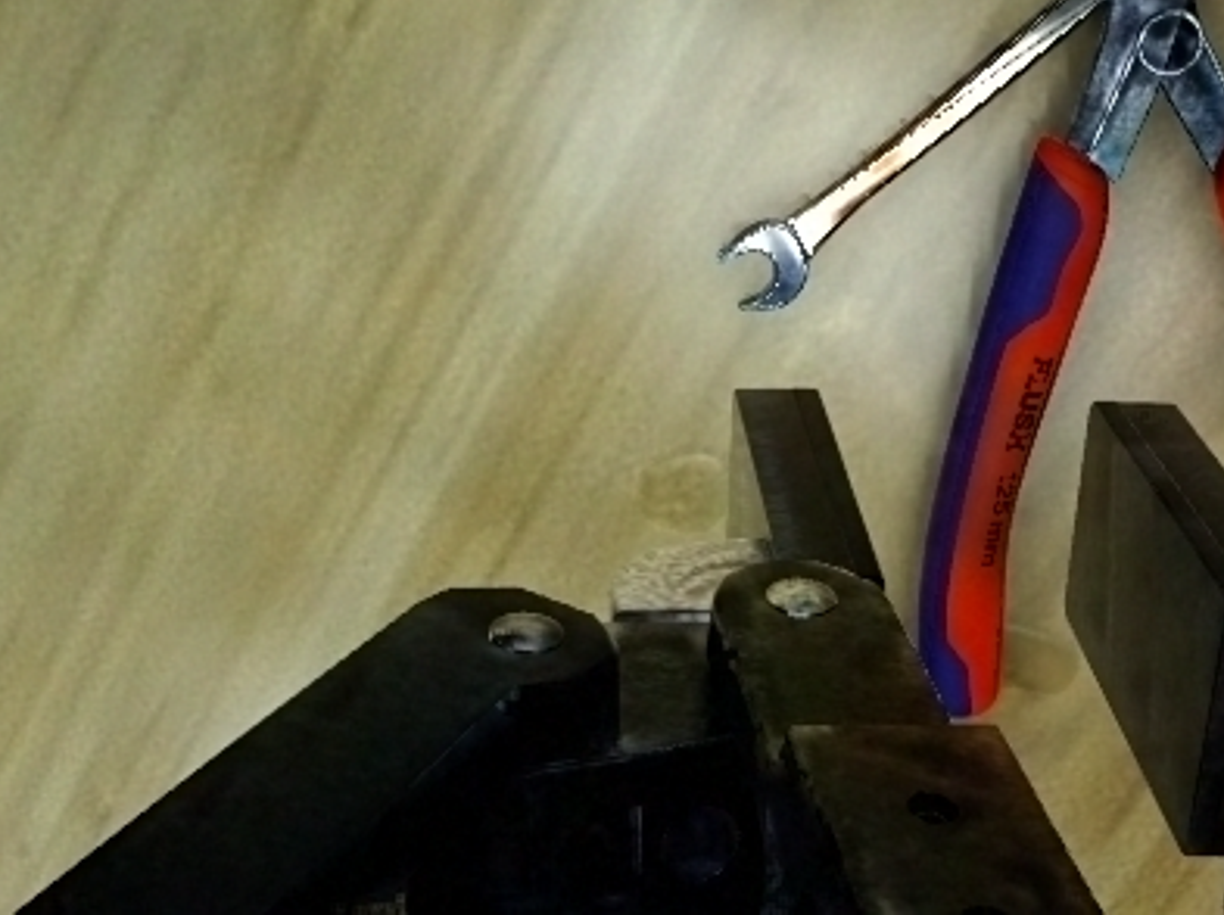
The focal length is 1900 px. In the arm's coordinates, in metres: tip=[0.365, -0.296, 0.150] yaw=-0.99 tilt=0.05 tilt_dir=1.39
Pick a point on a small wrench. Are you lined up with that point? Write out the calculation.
Small wrench: pixel (786, 278)
Spot straight below the gripper: (821, 201)
Error right in the picture ≈ -0.004 m
Error up in the picture ≈ -0.012 m
Picture right, in the arm's axes = (cos(yaw), sin(yaw)) = (cos(-0.99), sin(-0.99)) = (0.549, -0.836)
Picture up, in the arm's axes = (-sin(yaw), cos(yaw)) = (0.836, 0.549)
Move = error right × picture right + error up × picture up = -0.004 × (0.549, -0.836) + (-0.012) × (0.836, 0.549) = (-0.012, -0.003) m
New position = tip + move = (0.365, -0.296) + (-0.012, -0.003) = (0.353, -0.299) m
Length of the move = √((-0.012)² + (-0.003)²) = 0.012 m
Lined up (within 0.02 m)? 0.012 < 0.02, so yes
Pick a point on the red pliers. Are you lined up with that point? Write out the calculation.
Red pliers: pixel (957, 546)
Spot straight below the gripper: (821, 201)
Error right in the picture ≈ 0.023 m
Error up in the picture ≈ -0.049 m
Picture right, in the arm's axes = (cos(yaw), sin(yaw)) = (cos(-0.99), sin(-0.99)) = (0.549, -0.836)
Picture up, in the arm's axes = (-sin(yaw), cos(yaw)) = (0.836, 0.549)
Move = error right × picture right + error up × picture up = 0.023 × (0.549, -0.836) + (-0.049) × (0.836, 0.549) = (-0.028, -0.046) m
New position = tip + move = (0.365, -0.296) + (-0.028, -0.046) = (0.337, -0.342) m
Length of the move = √((-0.028)² + (-0.046)²) = 0.054 m
Lined up (within 0.02 m)? 0.054 ≥ 0.02, so no
